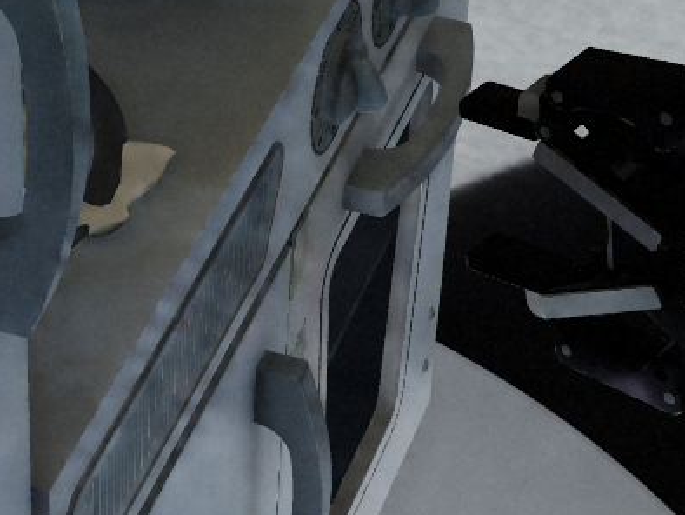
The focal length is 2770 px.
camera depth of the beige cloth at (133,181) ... 87.5 centimeters.
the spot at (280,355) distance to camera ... 100.2 centimeters.
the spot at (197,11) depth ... 95.6 centimeters.
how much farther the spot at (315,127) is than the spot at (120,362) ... 18.9 centimeters.
